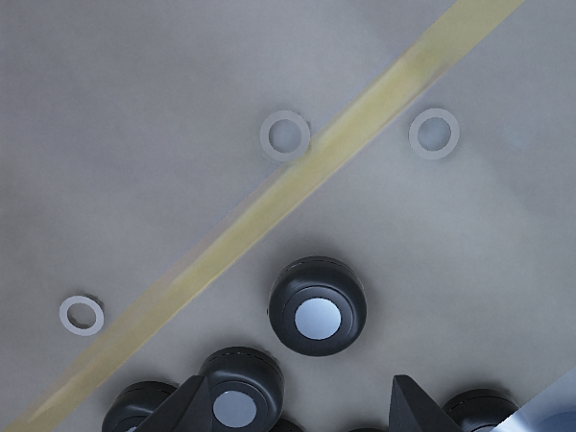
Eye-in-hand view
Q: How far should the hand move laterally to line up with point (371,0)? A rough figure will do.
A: Right by 2 centimetres.
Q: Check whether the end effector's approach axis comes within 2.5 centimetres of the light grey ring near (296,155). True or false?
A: False.
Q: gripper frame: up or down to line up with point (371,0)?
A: Up.
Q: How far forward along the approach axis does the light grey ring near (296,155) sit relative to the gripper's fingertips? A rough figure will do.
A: 5 centimetres.
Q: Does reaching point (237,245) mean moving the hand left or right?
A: Left.
